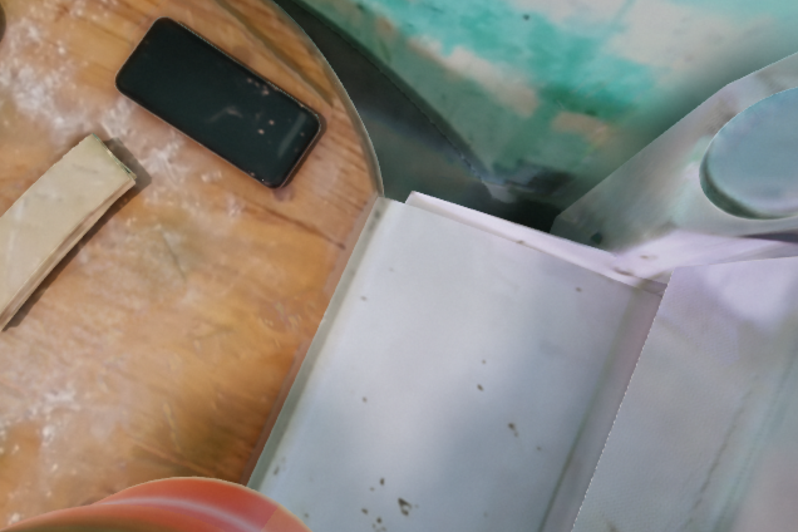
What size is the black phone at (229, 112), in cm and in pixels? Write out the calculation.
True size ≈ 16.5 cm
Endpoints: (134, 48), (300, 159)
Size in pixels = √((300 − 134)² + (159 − 48)²) = 200 px
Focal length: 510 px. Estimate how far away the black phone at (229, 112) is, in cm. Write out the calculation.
Depth = focal length × true size / size in pixels = 510 × 16.5 / 200 = 42.1 cm
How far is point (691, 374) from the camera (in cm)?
27.6
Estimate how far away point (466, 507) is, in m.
0.36
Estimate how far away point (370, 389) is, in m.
0.39
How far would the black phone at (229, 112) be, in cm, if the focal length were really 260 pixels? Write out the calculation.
Depth = focal length × true size / size in pixels = 260 × 16.5 / 200 = 21.4 cm
